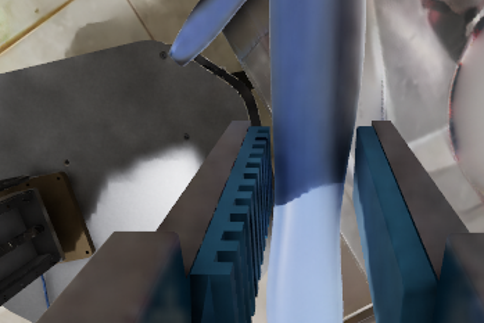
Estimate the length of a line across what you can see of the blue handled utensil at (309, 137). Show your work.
Real size ~ 1.5 cm
Edges: (273, 137), (352, 138)
Apparent size = sqrt((352 - 273)**2 + (138 - 137)**2) = 79 px
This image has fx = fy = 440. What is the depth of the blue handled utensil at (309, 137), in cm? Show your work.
Distance from the camera = focal length * real size / apparent size = 440 * 1.5 / 79 = 8.4 cm
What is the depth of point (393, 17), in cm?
26.2
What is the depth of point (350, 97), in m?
0.078
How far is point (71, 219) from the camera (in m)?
0.814
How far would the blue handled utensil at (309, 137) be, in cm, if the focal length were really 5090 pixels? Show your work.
Distance from the camera = focal length * real size / apparent size = 5090 * 1.5 / 79 = 96.6 cm
